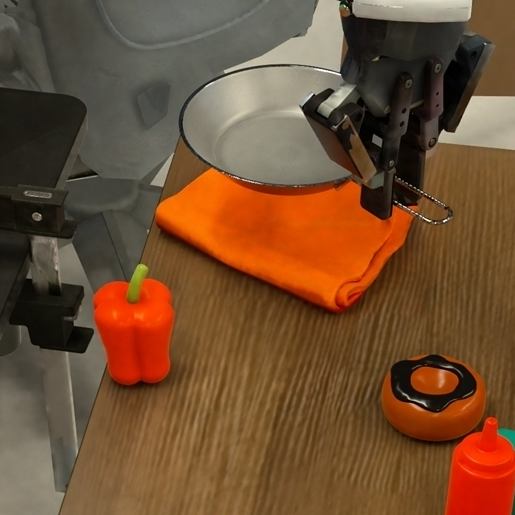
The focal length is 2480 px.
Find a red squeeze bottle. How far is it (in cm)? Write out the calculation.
Position in the image: (481, 501)
Edge pixels: (448, 489), (513, 499)
Apparent size = √((513 - 448)² + (499 - 489)²) = 66 px
True size ≈ 3.5 cm
Depth = focal length · true size / apparent size = 2480 · 3.5 / 66 = 131.5 cm
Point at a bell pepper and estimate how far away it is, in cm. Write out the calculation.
Position in the image: (127, 331)
Edge pixels: (128, 282), (144, 381)
Apparent size = √((144 - 128)² + (381 - 282)²) = 100 px
True size ≈ 6.3 cm
Depth = focal length · true size / apparent size = 2480 · 6.3 / 100 = 156.2 cm
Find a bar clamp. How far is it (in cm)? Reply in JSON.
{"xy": [44, 302], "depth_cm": 158.9}
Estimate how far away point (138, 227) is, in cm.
250.8
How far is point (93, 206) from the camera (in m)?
2.493
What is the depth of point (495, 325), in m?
1.546
